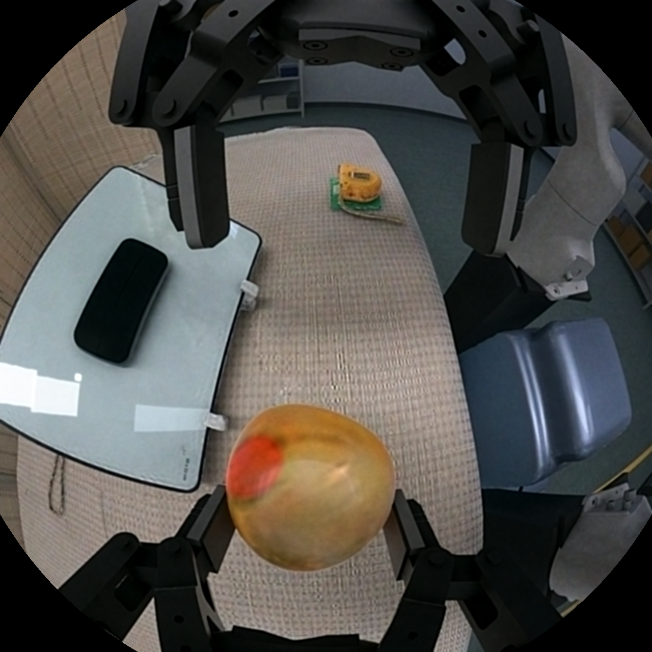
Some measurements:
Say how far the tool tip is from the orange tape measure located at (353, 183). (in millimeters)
397
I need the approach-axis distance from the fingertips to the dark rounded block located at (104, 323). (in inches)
2.5
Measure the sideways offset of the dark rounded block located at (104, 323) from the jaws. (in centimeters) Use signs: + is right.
-16.9
